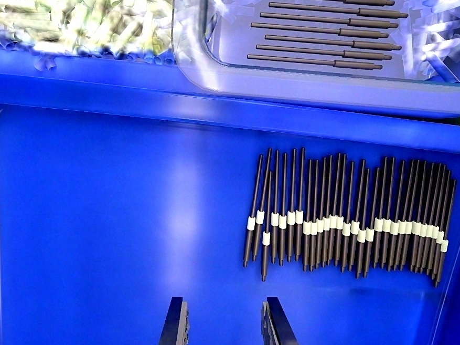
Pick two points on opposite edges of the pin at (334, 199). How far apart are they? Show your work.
Real size ≈ 8.8 cm
Opposite edges: (329, 265), (338, 152)
Size in pixels = √((338 − 329)² + (265 − 152)²) = 113 px
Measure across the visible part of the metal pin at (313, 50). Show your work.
Real size ≈ 8.9 cm
Opposite edges: (255, 46), (391, 57)
Size in pixels = √((391 − 255)² + (57 − 46)²) = 136 px
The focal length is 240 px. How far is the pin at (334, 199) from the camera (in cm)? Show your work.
Depth = focal length × real size / size in pixels = 240 × 8.8 / 113 = 18.7 cm
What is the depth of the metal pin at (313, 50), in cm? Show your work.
Depth = focal length × real size / size in pixels = 240 × 8.9 / 136 = 15.7 cm
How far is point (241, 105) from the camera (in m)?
0.138
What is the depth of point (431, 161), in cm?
18.2
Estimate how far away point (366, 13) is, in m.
0.155
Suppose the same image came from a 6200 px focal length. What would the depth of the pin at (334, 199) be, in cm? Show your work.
Depth = focal length × real size / size in pixels = 6200 × 8.8 / 113 = 482.8 cm
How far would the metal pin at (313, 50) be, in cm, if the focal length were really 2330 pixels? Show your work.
Depth = focal length × real size / size in pixels = 2330 × 8.9 / 136 = 152.5 cm
